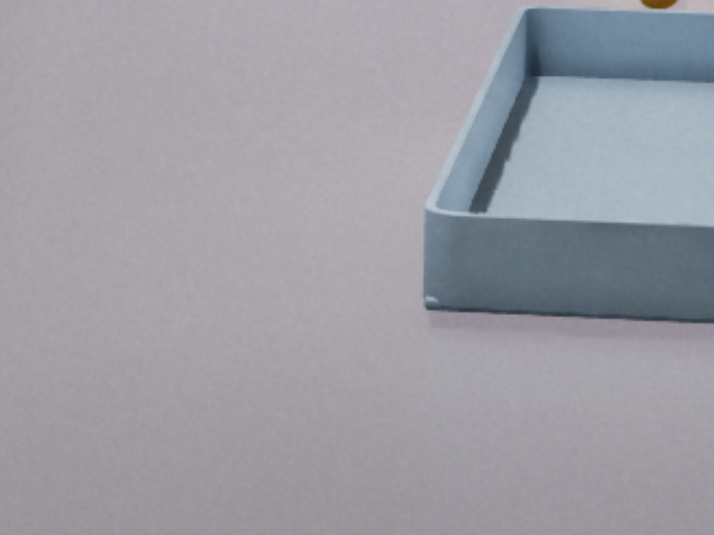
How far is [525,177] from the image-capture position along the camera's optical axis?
98.3 cm

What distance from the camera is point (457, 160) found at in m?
0.918

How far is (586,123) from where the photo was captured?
3.423 ft

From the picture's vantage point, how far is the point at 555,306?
86.8cm

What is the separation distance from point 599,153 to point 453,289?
14.9 centimetres

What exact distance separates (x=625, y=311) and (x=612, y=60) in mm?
240

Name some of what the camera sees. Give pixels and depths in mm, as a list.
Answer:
- pale blue tray (636, 184): 978 mm

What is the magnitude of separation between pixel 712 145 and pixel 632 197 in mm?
63

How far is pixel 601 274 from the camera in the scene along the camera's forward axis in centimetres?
86.5

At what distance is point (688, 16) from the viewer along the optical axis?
3.581ft

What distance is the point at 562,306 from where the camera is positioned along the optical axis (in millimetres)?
867

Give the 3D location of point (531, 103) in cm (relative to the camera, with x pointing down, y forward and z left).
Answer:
(-4.3, 106.6, -4.6)

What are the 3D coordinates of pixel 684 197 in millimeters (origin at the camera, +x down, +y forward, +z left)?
(-17, 966, -78)

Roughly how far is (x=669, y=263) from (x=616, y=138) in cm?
16.7

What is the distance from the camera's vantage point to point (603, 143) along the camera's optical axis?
3.351 feet
